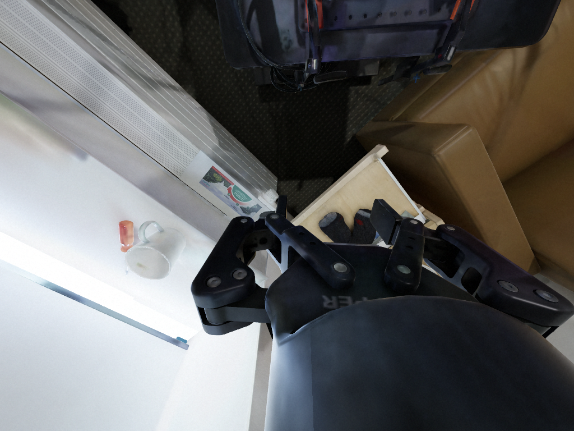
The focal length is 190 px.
<question>If the gripper were to line up with the cord at (242, 17), would it shift left or right?</question>
<answer>left</answer>
<question>which way to nudge the arm for the spot at pixel (445, 30), left or right</question>
<answer>right</answer>
<question>Give the two-axis move, ignoring depth, that centers the gripper on the spot at pixel (259, 19). Measure in cm.</question>
<answer>left: 9.8 cm and up: 21.7 cm</answer>
<question>Distance the end effector must still advance to come level with the cord at (242, 17)? Measure in cm.</question>
<answer>27.6 cm</answer>
